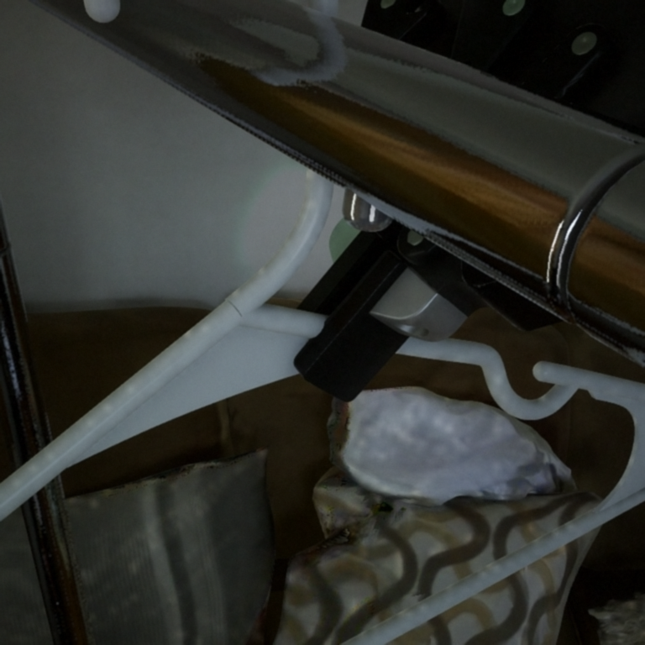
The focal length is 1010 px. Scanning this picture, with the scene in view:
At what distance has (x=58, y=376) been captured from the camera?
1.598 m

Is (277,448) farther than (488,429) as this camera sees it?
Yes

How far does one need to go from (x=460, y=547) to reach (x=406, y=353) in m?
1.186

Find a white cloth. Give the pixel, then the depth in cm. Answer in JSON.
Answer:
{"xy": [442, 464], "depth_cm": 150.6}

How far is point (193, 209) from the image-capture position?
1.759m

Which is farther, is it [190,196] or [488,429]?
[190,196]

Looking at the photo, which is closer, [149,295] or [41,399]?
[41,399]

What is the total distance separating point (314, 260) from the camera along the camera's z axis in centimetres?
181.7

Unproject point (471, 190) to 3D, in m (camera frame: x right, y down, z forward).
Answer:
(0.020, -0.017, 0.133)

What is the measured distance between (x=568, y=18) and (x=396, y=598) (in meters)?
1.207

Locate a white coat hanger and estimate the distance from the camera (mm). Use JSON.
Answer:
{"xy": [233, 349], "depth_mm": 241}

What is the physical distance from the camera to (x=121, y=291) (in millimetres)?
1835

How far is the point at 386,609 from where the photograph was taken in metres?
1.357

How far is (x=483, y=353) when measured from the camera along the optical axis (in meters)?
0.295

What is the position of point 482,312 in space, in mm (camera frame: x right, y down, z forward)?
(268, -16, 1698)

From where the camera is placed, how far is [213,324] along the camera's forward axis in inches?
9.17

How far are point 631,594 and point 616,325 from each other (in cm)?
166.0

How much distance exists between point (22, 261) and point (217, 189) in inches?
14.83

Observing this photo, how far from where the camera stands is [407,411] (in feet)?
5.057
